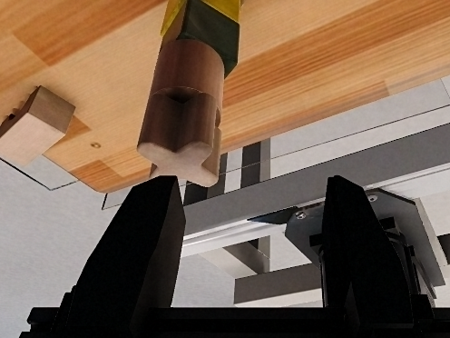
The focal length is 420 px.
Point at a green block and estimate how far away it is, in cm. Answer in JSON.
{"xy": [219, 28], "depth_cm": 17.9}
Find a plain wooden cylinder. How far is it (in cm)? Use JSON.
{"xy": [198, 63], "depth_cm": 15.8}
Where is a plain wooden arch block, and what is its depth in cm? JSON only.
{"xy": [18, 135], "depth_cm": 29.7}
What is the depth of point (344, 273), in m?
0.094
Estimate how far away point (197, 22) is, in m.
0.172
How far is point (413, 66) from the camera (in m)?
0.280
